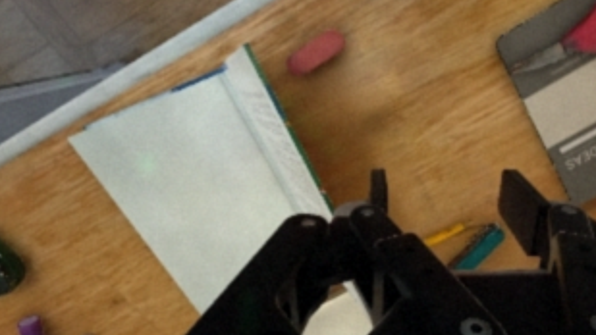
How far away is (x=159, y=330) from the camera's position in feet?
1.628

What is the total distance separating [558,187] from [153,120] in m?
0.398

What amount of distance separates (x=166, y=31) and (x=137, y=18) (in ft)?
0.250

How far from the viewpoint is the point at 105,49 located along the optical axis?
45.83 inches

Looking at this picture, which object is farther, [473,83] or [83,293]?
[83,293]

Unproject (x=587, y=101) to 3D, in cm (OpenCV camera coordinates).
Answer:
(27.9, -6.3, 28.7)

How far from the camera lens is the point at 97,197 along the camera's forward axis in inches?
17.20

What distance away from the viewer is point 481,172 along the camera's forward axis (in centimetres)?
34.4

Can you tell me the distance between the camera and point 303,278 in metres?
0.118

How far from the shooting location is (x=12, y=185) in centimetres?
44.8

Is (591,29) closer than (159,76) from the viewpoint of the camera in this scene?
Yes

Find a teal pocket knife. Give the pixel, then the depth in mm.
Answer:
(475, 249), 362 mm

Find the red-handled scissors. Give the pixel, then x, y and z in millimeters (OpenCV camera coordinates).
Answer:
(589,25), at (253, -123, 255)

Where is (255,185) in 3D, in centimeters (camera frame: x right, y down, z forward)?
(-2.9, 1.6, 36.4)

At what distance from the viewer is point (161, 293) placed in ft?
1.555

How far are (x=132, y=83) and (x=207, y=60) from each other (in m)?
0.076

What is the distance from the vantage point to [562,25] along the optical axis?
269 millimetres

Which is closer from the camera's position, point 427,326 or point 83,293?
point 427,326

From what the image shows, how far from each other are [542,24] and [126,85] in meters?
0.384
